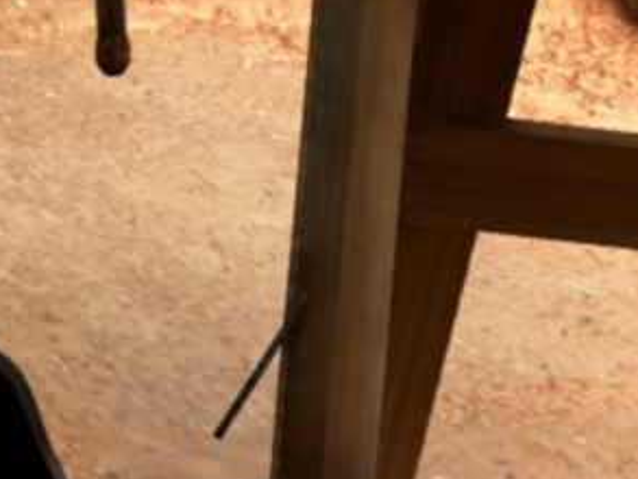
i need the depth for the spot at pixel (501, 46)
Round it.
approx. 3.9 m
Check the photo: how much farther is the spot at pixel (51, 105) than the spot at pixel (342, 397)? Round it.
approx. 1.3 m
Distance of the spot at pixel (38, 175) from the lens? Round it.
approx. 4.6 m
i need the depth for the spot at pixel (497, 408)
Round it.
approx. 4.4 m
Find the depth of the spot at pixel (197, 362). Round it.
approx. 4.4 m
